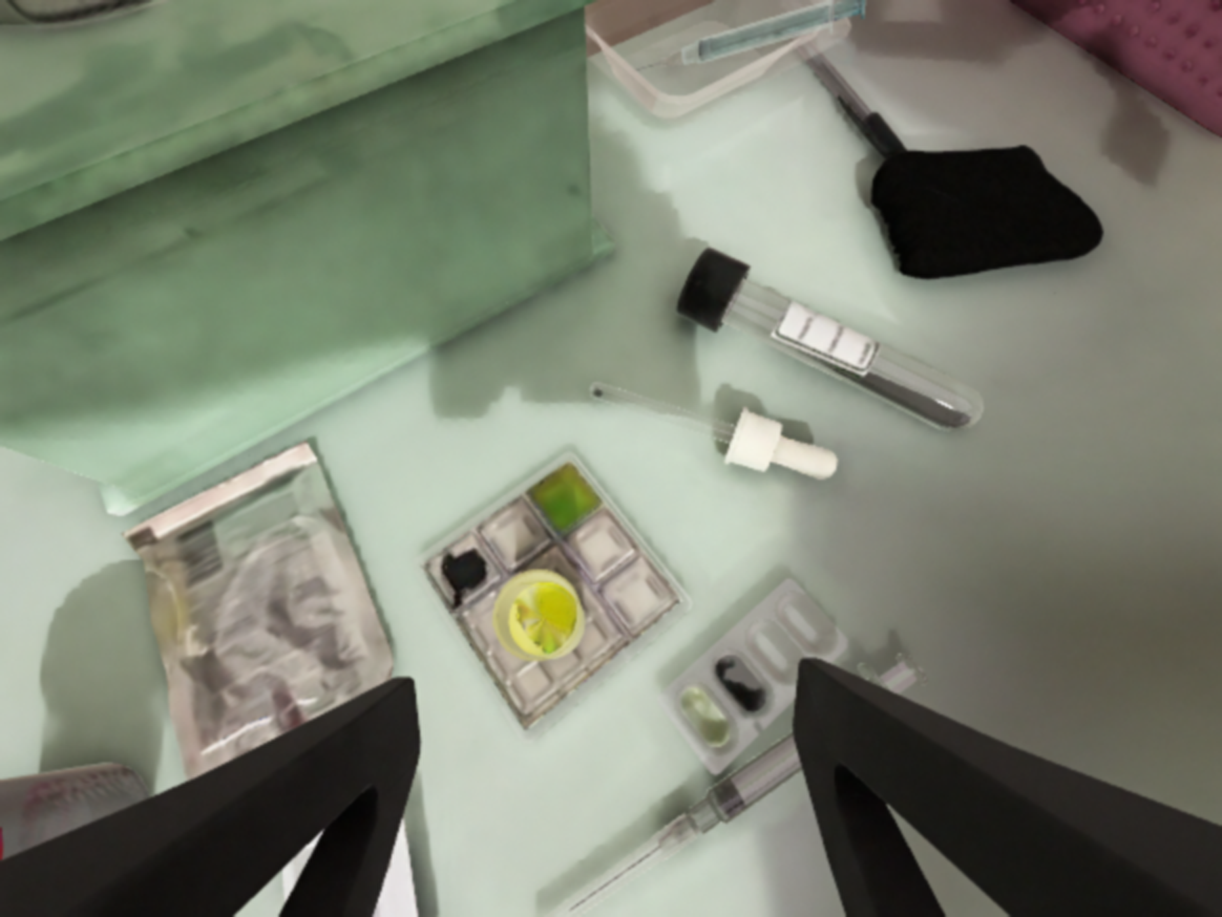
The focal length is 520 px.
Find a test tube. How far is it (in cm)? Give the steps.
Location: (755, 310)
Edges: (731, 300), (979, 419)
Span in the image = sqrt((979 - 731)^2 + (419 - 300)^2) = 275 px
Real span ≈ 10.9 cm
Depth = focal length * real span / span in the image = 520 * 10.9 / 275 = 20.6 cm
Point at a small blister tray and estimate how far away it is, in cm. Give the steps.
Location: (749, 673)
Edges: (683, 738), (822, 611)
Span in the image = sqrt((822 - 683)^2 + (738 - 611)^2) = 188 px
Real span ≈ 6.7 cm
Depth = focal length * real span / span in the image = 520 * 6.7 / 188 = 18.5 cm
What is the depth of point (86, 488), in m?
0.21
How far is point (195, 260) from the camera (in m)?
0.15
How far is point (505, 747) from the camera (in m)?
0.18
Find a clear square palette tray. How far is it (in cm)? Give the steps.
Location: (560, 503)
Edges: (467, 655), (631, 523)
Span in the image = sqrt((631 - 467)^2 + (655 - 523)^2) = 211 px
Real span ≈ 7.6 cm
Depth = focal length * real span / span in the image = 520 * 7.6 / 211 = 18.7 cm
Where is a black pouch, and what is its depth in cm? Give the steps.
Location: (959, 224)
Edges: (882, 216), (1090, 206)
Span in the image = sqrt((1090 - 882)^2 + (216 - 206)^2) = 208 px
Real span ≈ 9.8 cm
Depth = focal length * real span / span in the image = 520 * 9.8 / 208 = 24.5 cm
